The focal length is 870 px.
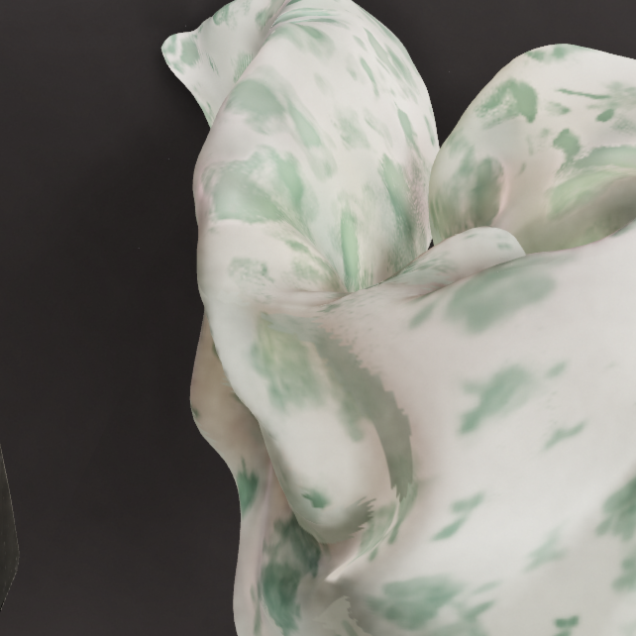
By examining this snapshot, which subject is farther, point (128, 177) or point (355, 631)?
point (128, 177)

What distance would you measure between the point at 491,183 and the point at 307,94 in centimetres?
4.0

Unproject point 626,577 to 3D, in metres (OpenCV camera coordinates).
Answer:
(0.043, 0.036, 0.122)

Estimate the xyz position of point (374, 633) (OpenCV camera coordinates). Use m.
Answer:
(0.008, 0.043, 0.121)

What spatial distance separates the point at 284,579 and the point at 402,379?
0.208 feet

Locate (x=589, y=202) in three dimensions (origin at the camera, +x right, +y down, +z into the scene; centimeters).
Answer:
(4.3, -1.8, 13.5)

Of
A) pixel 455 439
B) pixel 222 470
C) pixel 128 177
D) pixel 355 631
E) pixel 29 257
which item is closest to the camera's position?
pixel 455 439

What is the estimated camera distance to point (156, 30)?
0.904ft

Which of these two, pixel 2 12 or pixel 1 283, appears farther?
pixel 1 283

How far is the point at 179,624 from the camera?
47.7 cm

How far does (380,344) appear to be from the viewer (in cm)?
10.0

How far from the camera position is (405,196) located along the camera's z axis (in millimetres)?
187

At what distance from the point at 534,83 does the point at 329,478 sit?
95 millimetres

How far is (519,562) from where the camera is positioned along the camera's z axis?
0.111m

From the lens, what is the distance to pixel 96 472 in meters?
0.405

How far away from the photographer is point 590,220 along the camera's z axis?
0.133 metres

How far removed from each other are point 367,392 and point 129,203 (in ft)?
0.746

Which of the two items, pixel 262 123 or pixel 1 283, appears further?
pixel 1 283

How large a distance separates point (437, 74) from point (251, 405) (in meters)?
0.198

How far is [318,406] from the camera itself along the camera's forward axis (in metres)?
0.114

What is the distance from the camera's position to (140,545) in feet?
1.433

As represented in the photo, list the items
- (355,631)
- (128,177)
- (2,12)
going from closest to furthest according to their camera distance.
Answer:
1. (355,631)
2. (2,12)
3. (128,177)
